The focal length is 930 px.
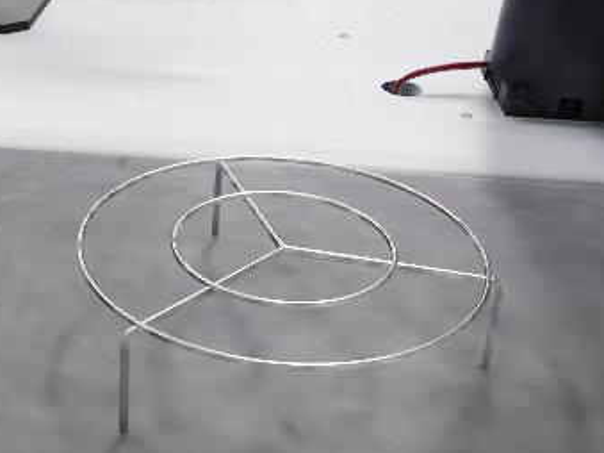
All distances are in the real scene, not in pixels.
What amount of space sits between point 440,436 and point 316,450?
33 millimetres

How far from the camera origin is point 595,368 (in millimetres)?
267

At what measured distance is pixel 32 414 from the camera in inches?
8.84

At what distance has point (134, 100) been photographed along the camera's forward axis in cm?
40.4

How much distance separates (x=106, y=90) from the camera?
1.348 ft

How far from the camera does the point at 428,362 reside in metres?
0.261

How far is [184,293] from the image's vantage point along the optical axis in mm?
279

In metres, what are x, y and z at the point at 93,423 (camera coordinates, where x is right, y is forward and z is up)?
(-0.051, 0.224, -0.048)

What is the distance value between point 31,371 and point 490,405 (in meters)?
0.121

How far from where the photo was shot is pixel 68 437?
0.219 m

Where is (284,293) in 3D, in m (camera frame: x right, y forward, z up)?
(-0.006, 0.285, -0.021)

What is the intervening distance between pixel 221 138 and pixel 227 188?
4.3 centimetres

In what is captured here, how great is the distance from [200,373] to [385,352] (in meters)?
0.054

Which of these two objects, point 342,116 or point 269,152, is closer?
point 269,152

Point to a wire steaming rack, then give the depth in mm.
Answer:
[378,284], 235 mm

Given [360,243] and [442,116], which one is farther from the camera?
[442,116]

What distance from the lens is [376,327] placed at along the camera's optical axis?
0.898 feet

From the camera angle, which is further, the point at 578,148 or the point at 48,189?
the point at 578,148
